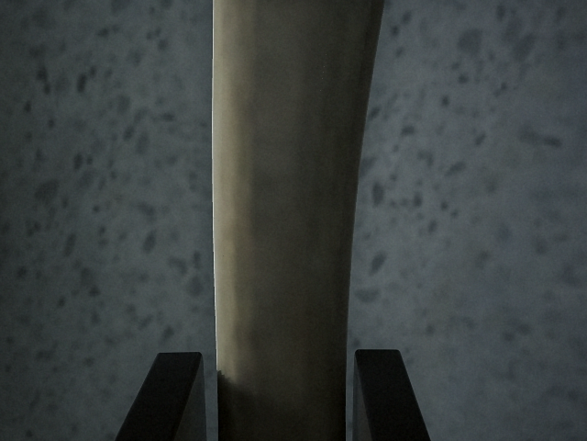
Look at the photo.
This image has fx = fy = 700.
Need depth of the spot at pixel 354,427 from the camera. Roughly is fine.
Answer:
11 cm
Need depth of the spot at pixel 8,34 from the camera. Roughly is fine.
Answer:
15 cm
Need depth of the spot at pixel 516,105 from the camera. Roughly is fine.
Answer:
15 cm
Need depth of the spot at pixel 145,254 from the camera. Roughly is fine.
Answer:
16 cm
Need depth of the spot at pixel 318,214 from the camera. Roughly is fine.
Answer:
10 cm
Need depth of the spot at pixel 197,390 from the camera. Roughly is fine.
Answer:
10 cm
